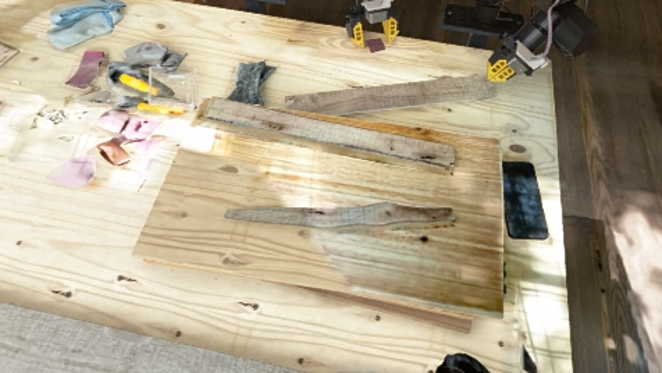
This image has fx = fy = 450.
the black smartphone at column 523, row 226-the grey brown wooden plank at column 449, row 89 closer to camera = the black smartphone
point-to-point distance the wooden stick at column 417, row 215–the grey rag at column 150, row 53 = 71 cm
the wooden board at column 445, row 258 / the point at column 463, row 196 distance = 12 cm
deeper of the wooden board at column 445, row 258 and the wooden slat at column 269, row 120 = the wooden slat
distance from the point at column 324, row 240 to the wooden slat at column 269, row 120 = 26 cm
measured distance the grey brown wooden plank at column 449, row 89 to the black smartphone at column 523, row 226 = 34 cm
